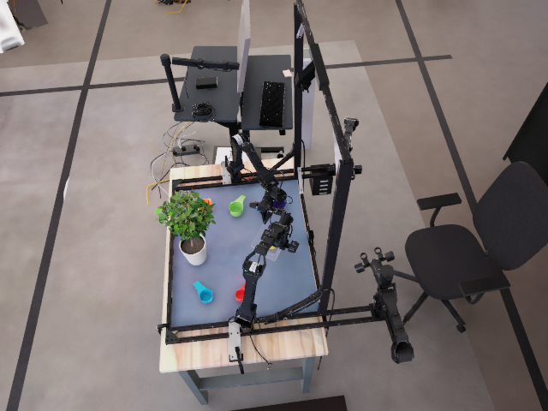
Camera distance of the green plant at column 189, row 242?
216 centimetres
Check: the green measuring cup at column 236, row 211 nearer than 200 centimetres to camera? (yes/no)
no
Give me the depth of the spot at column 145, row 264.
320 centimetres
